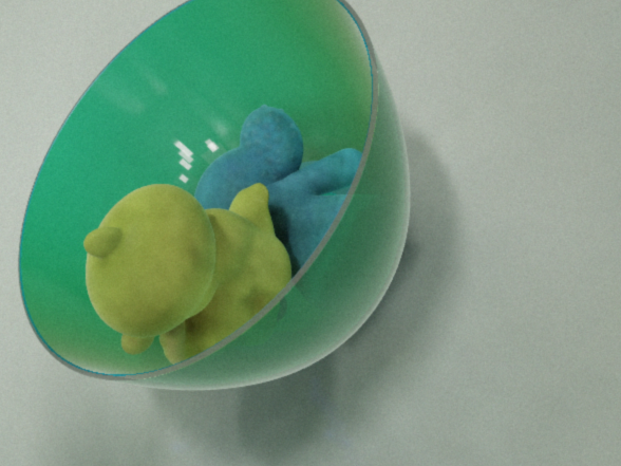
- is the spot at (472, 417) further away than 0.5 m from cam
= no
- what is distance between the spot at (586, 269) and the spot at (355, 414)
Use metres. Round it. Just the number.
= 0.09
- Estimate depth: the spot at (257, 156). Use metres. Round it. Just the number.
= 0.28
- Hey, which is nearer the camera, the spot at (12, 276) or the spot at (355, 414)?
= spot at (355, 414)
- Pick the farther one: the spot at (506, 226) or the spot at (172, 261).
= spot at (506, 226)
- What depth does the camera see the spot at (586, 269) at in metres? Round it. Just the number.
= 0.24
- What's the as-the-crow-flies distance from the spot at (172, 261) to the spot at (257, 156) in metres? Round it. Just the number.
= 0.10
